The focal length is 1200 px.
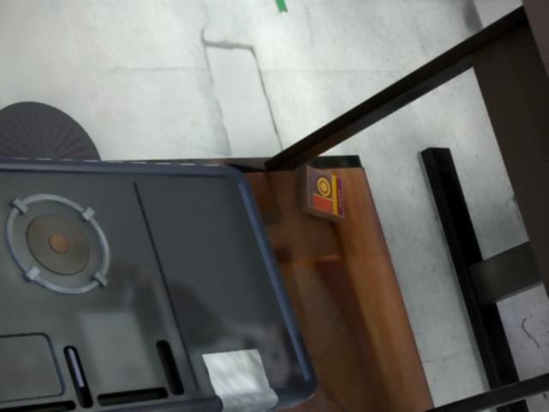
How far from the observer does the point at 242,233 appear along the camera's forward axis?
5.365ft

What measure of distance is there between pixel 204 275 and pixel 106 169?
0.189m

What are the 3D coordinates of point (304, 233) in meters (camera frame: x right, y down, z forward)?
(0.052, 0.049, 2.117)

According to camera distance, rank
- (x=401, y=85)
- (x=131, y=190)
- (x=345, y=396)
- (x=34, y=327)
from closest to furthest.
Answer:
(x=34, y=327) < (x=131, y=190) < (x=401, y=85) < (x=345, y=396)

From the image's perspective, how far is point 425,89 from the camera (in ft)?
6.244

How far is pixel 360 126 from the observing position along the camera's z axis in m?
2.005

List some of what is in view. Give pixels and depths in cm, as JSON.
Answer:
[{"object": "small box", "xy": [321, 189], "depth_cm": 214.9}]

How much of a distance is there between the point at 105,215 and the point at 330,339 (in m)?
0.684

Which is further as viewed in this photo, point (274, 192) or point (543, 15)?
point (274, 192)

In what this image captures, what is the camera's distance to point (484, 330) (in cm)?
236.8

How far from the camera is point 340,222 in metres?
2.188

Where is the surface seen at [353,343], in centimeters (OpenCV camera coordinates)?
(13.9, 24.1, 210.2)

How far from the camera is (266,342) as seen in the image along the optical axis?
159.3 centimetres

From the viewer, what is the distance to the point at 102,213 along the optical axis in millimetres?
1496

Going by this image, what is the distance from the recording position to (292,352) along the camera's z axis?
1616mm

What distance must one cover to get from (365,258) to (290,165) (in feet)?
0.761

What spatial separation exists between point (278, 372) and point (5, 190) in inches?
17.14

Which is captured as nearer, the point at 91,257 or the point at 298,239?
the point at 91,257
